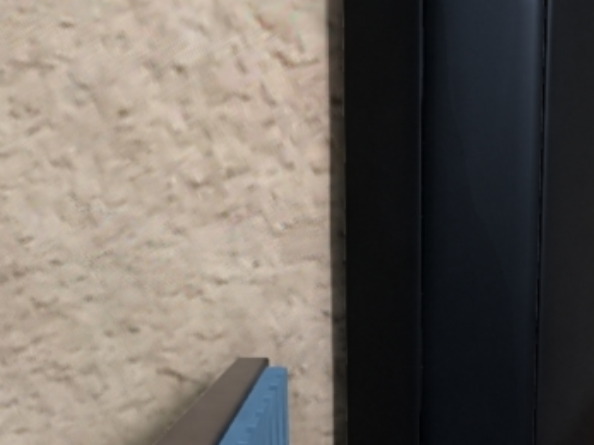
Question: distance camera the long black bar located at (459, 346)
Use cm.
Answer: around 10.7 cm

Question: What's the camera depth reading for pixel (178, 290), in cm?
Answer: around 13.3 cm

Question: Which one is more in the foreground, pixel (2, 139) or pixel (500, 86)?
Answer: pixel (500, 86)

